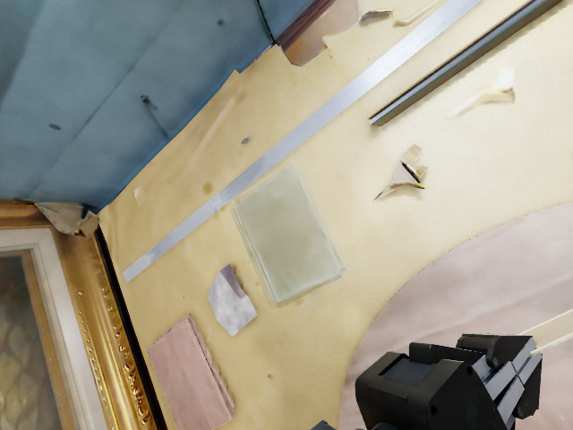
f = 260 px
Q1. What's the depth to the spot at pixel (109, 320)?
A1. approximately 534 mm

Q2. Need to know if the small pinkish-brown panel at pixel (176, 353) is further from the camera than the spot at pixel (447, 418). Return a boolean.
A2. true

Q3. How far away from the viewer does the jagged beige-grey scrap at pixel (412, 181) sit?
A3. approximately 321 mm

